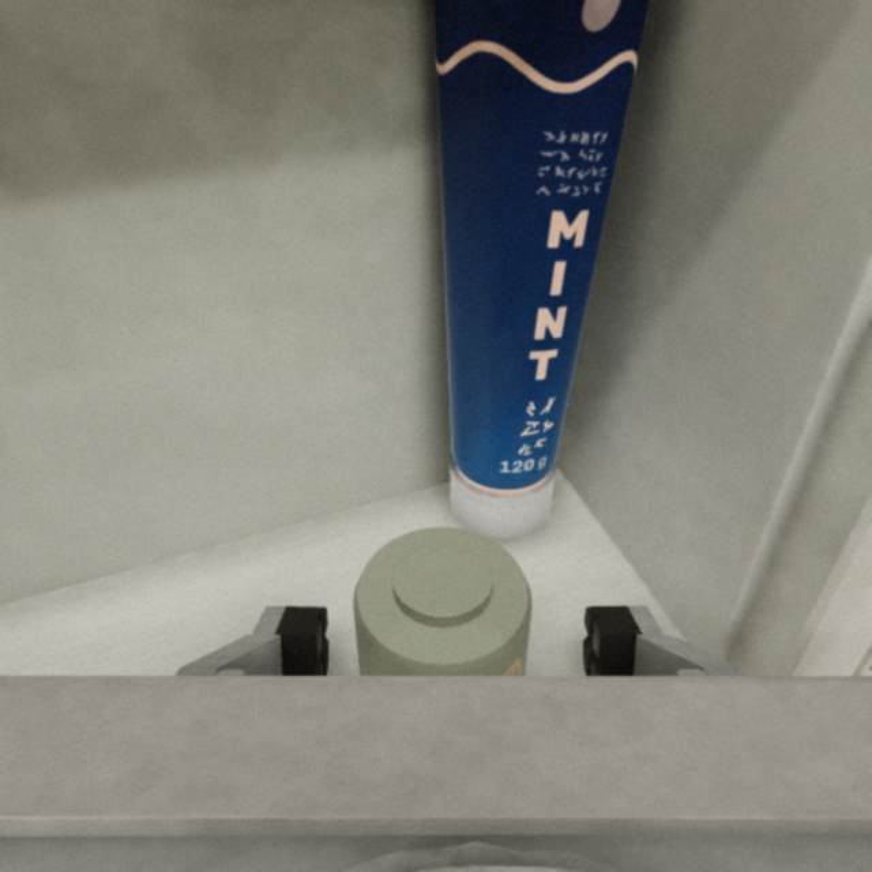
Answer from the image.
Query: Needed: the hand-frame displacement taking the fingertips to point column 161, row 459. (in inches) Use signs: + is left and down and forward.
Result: [3.3, -1.3, 1.4]
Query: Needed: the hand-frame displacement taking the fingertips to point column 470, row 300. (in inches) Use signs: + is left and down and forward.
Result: [-0.2, -3.1, 1.1]
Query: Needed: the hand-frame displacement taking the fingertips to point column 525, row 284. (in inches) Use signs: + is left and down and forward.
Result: [-0.7, -3.3, 0.8]
